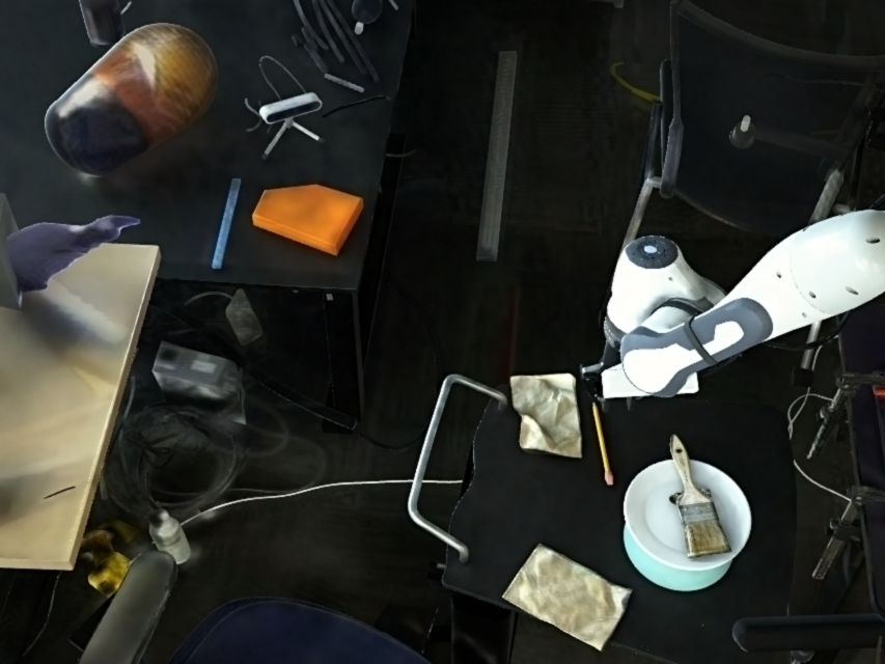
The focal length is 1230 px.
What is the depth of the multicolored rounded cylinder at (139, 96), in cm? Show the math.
True size ≈ 38.1 cm
Opposite edges: (66, 164), (202, 39)
Apparent size = √((202 - 66)² + (164 - 39)²) = 185 px
Depth = focal length · true size / apparent size = 1230 · 38.1 / 185 = 253.3 cm
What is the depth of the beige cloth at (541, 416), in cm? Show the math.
True size ≈ 10.0 cm
Opposite edges: (521, 419), (578, 413)
Apparent size = √((578 - 521)² + (419 - 413)²) = 57 px
Depth = focal length · true size / apparent size = 1230 · 10.0 / 57 = 215.8 cm
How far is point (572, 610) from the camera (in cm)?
182.3
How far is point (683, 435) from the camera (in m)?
2.041
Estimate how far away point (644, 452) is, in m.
2.014
